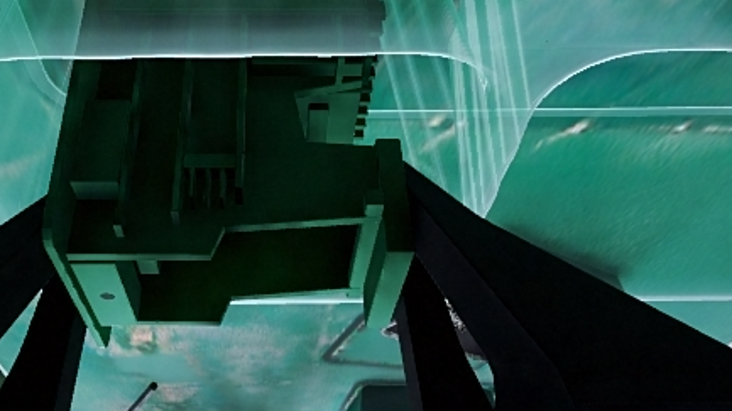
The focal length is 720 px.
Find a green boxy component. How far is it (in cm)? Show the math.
Pixel: (254, 205)
Endpoints: (45, 207), (405, 181)
Size in the image = sqrt((405 - 45)^2 + (207 - 181)^2) = 361 px
Actual size: about 5.8 cm
Distance = focal length * actual size / size in the image = 720 * 5.8 / 361 = 11.6 cm
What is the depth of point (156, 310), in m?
0.139
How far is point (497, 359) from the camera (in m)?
0.081
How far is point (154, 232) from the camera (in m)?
0.117
